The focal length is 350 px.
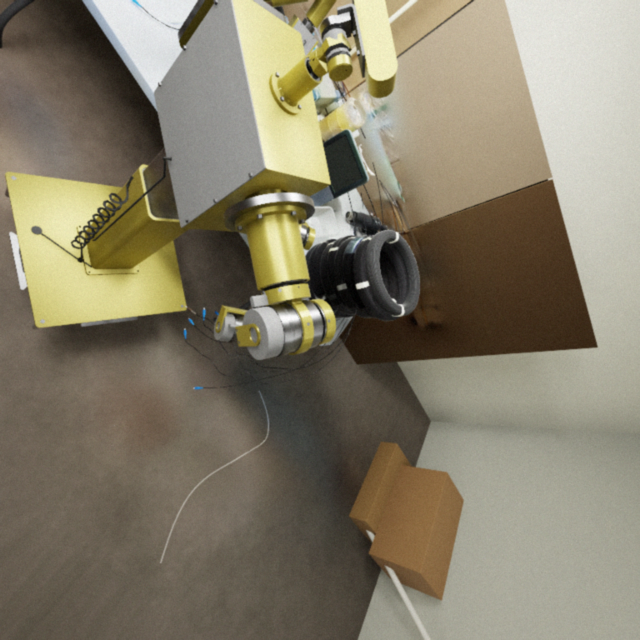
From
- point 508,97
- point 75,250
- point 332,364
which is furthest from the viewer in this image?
point 332,364

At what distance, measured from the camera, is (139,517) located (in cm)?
146.1

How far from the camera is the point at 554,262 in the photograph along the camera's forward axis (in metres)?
1.549

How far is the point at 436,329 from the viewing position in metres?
2.107

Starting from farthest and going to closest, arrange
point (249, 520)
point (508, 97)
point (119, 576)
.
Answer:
1. point (249, 520)
2. point (119, 576)
3. point (508, 97)

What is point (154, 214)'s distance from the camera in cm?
86.5

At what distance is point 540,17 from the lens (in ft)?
4.664

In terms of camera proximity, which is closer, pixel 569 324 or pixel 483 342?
pixel 569 324

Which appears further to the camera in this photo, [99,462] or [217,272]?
[217,272]

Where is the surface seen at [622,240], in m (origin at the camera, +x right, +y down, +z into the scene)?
(1.540, -0.405, 1.756)

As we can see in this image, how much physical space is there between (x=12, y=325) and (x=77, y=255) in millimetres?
378

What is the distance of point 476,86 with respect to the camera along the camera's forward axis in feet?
4.286

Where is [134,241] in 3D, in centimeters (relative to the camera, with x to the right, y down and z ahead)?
(-53.5, -22.7, 99.5)

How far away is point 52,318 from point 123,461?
2.253 feet

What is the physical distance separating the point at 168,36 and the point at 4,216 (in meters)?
0.885

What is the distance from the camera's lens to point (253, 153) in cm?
55.4

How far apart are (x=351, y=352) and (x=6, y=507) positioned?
6.552ft

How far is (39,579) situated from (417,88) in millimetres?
2313

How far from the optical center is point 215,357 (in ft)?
5.984

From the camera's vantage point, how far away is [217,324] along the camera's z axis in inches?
36.58

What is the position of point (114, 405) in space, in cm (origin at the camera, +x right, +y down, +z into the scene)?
(-86.5, 36.0, 145.4)

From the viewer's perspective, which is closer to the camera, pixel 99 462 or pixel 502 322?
pixel 99 462

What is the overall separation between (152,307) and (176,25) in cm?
93.9
